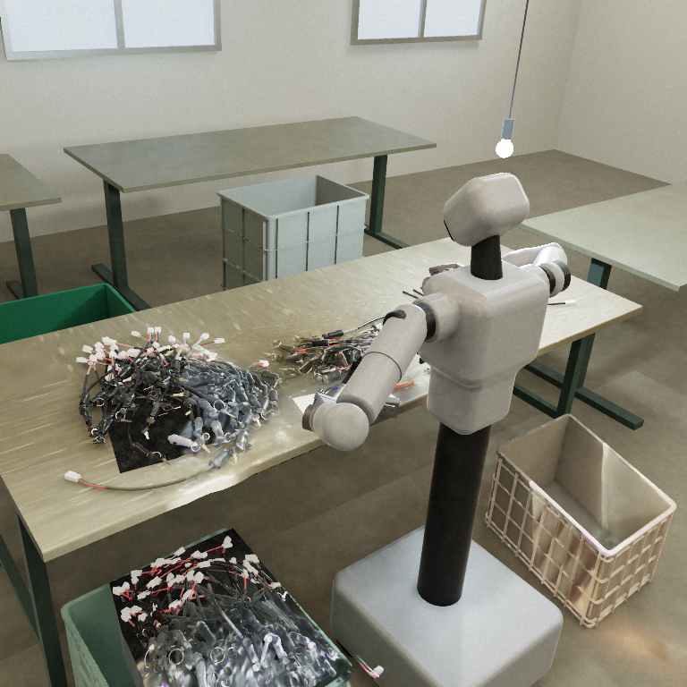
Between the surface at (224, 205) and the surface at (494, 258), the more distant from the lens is the surface at (224, 205).
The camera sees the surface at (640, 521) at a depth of 9ft.
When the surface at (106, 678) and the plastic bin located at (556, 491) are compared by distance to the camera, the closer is the surface at (106, 678).
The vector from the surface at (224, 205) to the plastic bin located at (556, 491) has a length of 6ft.
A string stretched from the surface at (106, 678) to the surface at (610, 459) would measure 6ft.
